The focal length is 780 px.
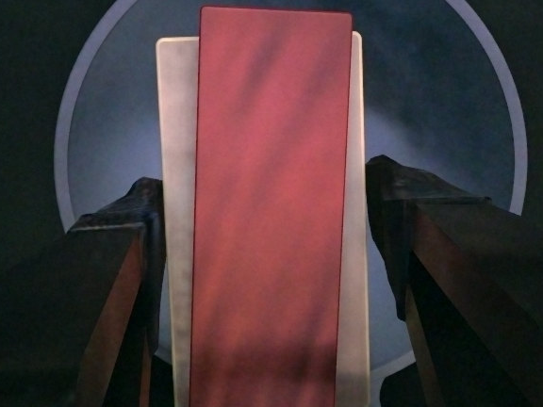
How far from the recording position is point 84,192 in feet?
0.688

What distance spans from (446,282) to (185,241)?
50 mm

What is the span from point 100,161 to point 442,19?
10.2 centimetres

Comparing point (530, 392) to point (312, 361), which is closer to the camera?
point (530, 392)

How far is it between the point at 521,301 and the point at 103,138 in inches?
6.41

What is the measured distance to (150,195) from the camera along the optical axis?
5.31 inches

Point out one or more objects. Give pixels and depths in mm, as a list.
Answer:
- red slab (246,314): 130 mm

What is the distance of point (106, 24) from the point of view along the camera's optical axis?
18.8 centimetres

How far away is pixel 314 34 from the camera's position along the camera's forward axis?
0.122 m

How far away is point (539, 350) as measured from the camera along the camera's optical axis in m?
0.077

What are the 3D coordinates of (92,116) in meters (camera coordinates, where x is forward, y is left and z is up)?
(0.213, 0.048, 0.024)

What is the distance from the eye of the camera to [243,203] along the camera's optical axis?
0.127m

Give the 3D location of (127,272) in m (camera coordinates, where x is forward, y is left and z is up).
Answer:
(0.108, 0.020, -0.009)

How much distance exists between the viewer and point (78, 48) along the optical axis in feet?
0.788

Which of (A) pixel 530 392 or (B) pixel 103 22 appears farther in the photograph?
(B) pixel 103 22

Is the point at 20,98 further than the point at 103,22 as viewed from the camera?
Yes

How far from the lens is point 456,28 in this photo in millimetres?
200

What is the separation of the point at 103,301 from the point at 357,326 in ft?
0.209
